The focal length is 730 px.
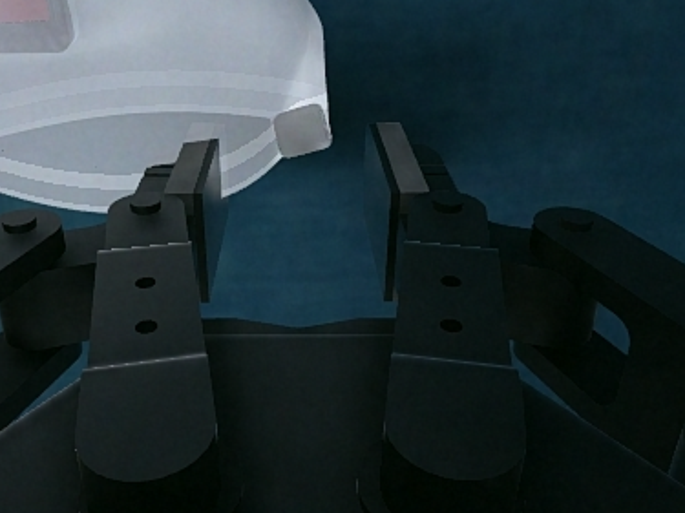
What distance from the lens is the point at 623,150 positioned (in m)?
0.181

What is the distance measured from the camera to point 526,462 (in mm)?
73

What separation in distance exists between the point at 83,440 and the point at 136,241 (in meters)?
0.048

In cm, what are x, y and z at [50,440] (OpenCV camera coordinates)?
(-2.9, 1.8, 7.3)

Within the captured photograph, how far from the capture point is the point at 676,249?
197 mm

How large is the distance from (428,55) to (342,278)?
6.2cm

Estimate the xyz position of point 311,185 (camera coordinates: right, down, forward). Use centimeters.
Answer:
(-0.8, -1.8, 18.0)

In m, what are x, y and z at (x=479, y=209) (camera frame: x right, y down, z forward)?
(0.021, -0.008, 0.117)

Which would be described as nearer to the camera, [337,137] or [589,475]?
[589,475]

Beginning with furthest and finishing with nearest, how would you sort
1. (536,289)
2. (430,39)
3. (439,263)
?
(430,39) → (536,289) → (439,263)

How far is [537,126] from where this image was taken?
17.6cm

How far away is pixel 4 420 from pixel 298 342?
4.9 centimetres

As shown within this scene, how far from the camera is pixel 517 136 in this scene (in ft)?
0.580

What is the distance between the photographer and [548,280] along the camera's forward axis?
11.3 centimetres

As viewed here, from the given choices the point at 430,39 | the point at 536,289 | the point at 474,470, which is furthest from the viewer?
the point at 430,39

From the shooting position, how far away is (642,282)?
0.100m

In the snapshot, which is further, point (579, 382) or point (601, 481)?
point (579, 382)

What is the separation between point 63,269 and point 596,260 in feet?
0.253

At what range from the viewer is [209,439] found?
0.062 metres

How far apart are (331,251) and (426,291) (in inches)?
4.09

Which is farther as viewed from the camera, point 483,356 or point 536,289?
point 536,289

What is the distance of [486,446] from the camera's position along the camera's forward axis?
0.063 meters

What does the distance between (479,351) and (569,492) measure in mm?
15
